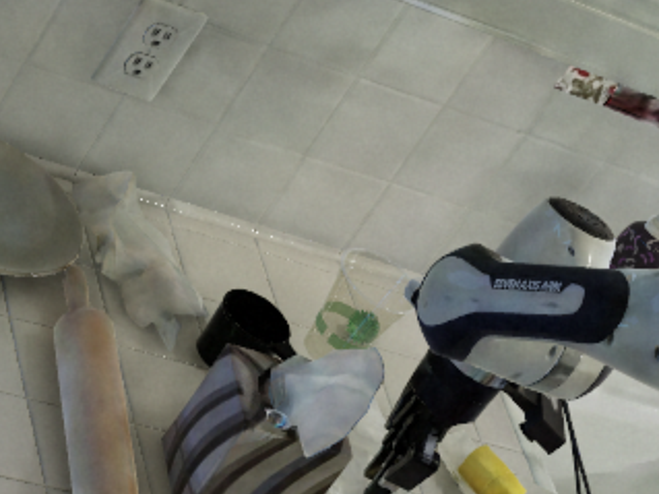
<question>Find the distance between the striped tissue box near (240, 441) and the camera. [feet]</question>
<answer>Around 6.8 feet</answer>
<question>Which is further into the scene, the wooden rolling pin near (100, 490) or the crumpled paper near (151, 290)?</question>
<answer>The crumpled paper</answer>
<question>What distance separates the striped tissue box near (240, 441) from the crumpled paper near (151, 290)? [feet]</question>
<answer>Around 1.0 feet</answer>
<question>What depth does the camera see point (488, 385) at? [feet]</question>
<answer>Around 7.0 feet</answer>
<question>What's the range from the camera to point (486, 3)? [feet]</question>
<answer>Around 6.7 feet</answer>
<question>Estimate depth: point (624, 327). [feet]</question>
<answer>Around 6.0 feet</answer>
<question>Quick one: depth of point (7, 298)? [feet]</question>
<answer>Around 7.4 feet</answer>
